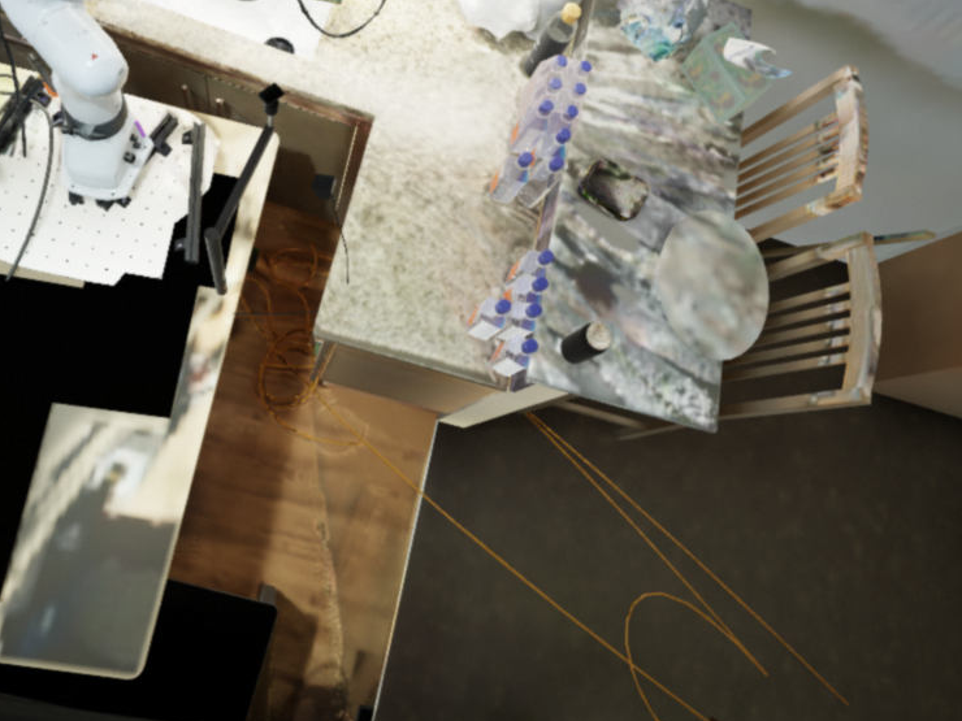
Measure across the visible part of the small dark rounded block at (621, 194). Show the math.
Actual span ≈ 15.2 cm
Opposite edges: (586, 172), (642, 207)
Apparent span = √((642 − 586)² + (207 − 172)²) = 66 px
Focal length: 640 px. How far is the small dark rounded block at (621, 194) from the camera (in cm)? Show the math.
Depth = focal length × actual span / apparent span = 640 × 15.2 / 66 = 147.4 cm
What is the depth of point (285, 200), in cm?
220.4
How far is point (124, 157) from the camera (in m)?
1.363
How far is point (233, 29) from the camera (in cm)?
172.0
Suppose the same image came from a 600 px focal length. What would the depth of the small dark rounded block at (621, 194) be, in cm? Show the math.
Depth = focal length × actual span / apparent span = 600 × 15.2 / 66 = 138.2 cm
